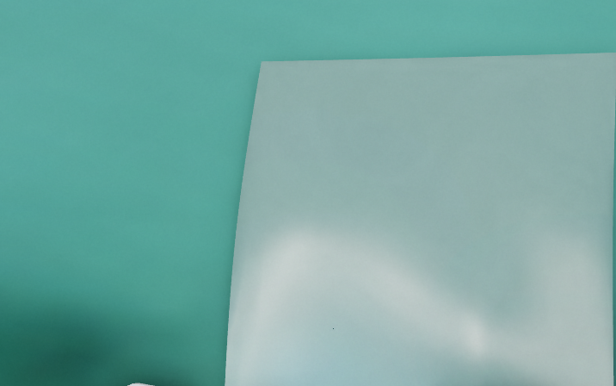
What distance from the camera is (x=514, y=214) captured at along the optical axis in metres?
0.324

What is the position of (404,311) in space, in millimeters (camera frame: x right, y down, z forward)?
(36, 44, 310)

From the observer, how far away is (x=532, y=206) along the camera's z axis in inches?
12.77

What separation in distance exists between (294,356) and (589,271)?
0.382 ft

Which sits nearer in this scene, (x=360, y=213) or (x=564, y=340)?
(x=564, y=340)

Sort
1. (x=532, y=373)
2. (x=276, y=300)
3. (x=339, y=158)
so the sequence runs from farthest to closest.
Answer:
(x=339, y=158)
(x=276, y=300)
(x=532, y=373)

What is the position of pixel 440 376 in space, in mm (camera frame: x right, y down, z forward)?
(48, 66, 299)

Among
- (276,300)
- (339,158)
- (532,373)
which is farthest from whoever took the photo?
(339,158)

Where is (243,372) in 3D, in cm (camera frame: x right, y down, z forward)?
(-2.4, 6.7, 31.1)

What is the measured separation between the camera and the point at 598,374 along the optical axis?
29.8 cm

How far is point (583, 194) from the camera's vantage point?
0.326m

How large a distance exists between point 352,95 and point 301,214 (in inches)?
2.39

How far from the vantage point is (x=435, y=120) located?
1.137ft

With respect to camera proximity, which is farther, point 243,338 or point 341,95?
point 341,95

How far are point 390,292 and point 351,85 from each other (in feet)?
0.314

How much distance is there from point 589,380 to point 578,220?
2.44 inches

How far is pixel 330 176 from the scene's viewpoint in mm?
337

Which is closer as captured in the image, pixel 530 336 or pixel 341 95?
pixel 530 336

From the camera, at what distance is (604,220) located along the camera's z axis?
32.2 cm

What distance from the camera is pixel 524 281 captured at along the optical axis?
0.312 m

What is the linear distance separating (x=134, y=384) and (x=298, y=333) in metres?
0.063

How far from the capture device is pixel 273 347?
312 millimetres

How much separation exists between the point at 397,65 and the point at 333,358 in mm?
133
